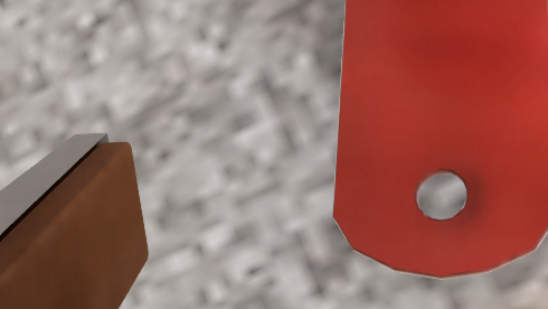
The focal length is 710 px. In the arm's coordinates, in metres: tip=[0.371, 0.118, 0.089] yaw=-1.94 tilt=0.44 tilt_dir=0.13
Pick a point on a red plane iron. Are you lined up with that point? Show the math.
Red plane iron: pixel (483, 76)
Spot straight below the gripper: (411, 186)
Gap right in the image: about 0.011 m
Gap up in the image: about 0.015 m
Image right, in the arm's axes = (cos(yaw), sin(yaw)) = (cos(-1.94), sin(-1.94)) = (-0.361, -0.933)
Image up, in the arm's axes = (-sin(yaw), cos(yaw)) = (0.933, -0.361)
Move = gap right * image right + gap up * image up = 0.011 * (-0.361, -0.933) + 0.015 * (0.933, -0.361) = (0.010, -0.016) m
New position = tip + move = (0.371, 0.118) + (0.010, -0.016) = (0.381, 0.102) m
Length of the move = sqrt(0.010^2 + (-0.016)^2) = 0.019 m
Lined up (within 0.02 m)? 0.019 < 0.02, so yes
